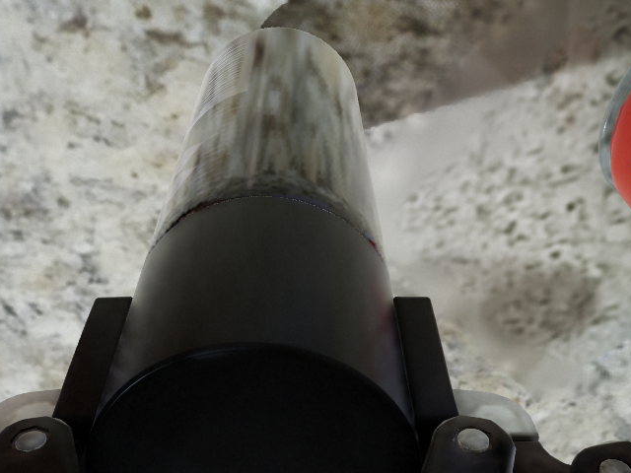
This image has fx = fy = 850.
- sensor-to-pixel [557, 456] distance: 37.9 centimetres
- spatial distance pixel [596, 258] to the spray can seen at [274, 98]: 18.0 centimetres
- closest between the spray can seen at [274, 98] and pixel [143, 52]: The spray can seen at [274, 98]
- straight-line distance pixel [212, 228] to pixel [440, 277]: 20.0 centimetres
